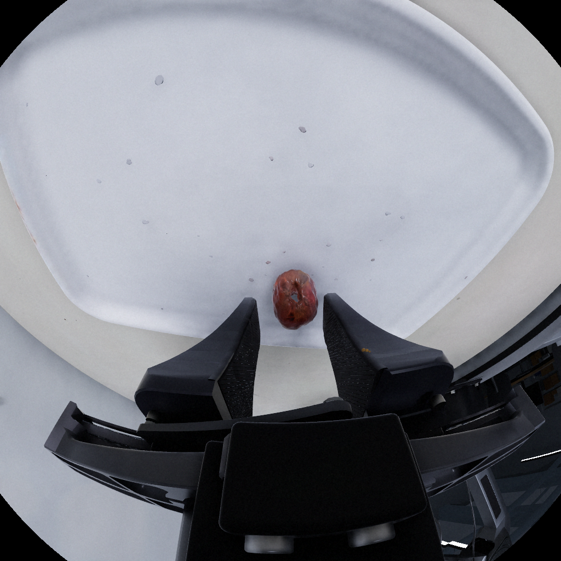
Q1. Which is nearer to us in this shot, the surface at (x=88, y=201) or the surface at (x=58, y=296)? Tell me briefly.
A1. the surface at (x=88, y=201)

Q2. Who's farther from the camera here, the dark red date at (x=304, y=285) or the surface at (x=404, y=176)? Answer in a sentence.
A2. That would be the dark red date at (x=304, y=285).

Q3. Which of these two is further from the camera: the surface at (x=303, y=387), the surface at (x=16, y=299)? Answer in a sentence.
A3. The surface at (x=303, y=387) is more distant.

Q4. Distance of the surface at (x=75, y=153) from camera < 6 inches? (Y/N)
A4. Y

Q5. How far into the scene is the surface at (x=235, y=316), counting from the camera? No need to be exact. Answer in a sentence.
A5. The camera is 4 inches from the surface at (x=235, y=316).

